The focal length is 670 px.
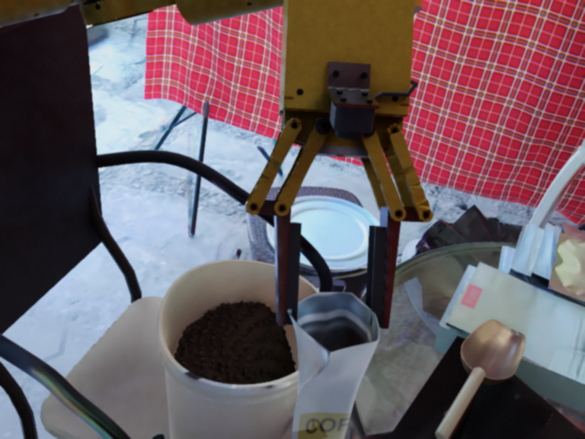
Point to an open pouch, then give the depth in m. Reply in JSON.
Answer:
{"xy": [321, 318], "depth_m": 0.466}

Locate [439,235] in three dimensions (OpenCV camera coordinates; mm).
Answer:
(314, 33, 1433)

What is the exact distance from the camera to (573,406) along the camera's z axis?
2.610 ft

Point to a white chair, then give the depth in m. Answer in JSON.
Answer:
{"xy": [570, 170], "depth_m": 1.420}

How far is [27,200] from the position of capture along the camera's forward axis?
105.2cm

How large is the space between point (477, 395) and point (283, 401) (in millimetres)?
254

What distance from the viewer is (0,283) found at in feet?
3.458

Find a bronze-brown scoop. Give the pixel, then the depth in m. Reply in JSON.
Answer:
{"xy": [484, 366], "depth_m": 0.764}

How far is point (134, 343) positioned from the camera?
120.9 centimetres

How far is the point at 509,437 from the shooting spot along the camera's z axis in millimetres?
696

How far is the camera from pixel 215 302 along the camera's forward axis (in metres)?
1.021

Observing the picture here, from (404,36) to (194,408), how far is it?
595mm

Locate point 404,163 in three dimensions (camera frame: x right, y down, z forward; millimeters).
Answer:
(74, -37, 440)

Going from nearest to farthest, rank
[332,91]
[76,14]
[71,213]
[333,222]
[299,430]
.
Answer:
[332,91]
[299,430]
[76,14]
[71,213]
[333,222]

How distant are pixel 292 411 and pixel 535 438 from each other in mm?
326

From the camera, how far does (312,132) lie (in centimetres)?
43.3

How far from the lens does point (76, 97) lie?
1.090 m

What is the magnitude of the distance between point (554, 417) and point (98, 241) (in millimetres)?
878

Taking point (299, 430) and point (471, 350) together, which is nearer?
point (299, 430)

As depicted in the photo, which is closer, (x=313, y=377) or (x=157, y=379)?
(x=313, y=377)
